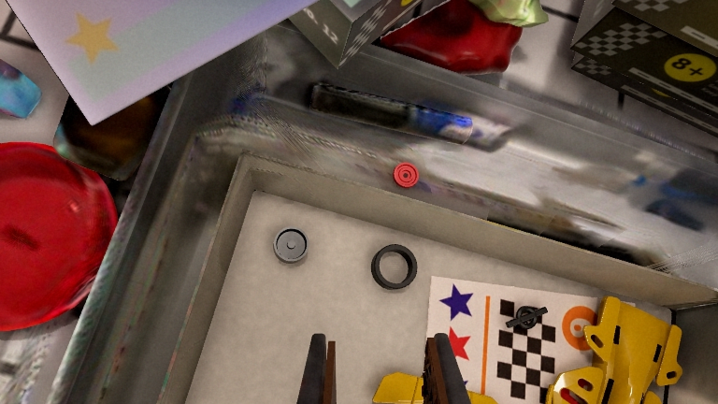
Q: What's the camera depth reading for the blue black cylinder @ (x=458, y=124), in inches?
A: 10.8 inches.
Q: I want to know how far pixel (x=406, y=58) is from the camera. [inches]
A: 10.4 inches.
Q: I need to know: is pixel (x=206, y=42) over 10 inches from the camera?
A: No.
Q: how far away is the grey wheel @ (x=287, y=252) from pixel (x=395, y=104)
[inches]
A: 3.5 inches.
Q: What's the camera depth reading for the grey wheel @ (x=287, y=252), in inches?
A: 10.1 inches.
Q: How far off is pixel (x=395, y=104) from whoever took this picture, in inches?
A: 10.7 inches.
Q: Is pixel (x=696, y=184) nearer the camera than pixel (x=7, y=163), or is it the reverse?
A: Pixel (x=7, y=163).
